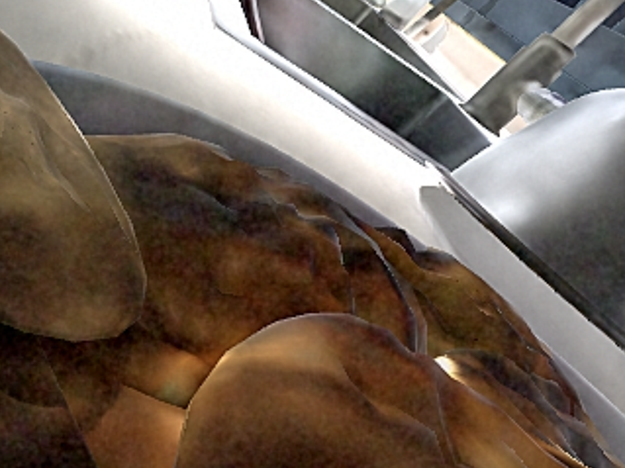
(1) Say the depth of the surface at <343, 51>. Give it in centimetres.
Solution: The estimated depth of the surface at <343, 51> from the camera is 65.9 cm.
(2) What's the camera depth reading for the surface at <408, 378> in centimetres?
Solution: The surface at <408, 378> sits 6.3 cm from the camera.
(3) Can you tell how far the steel tap at <506, 91> is from the camera in centimetres?
Solution: The estimated depth of the steel tap at <506, 91> from the camera is 68.3 cm.
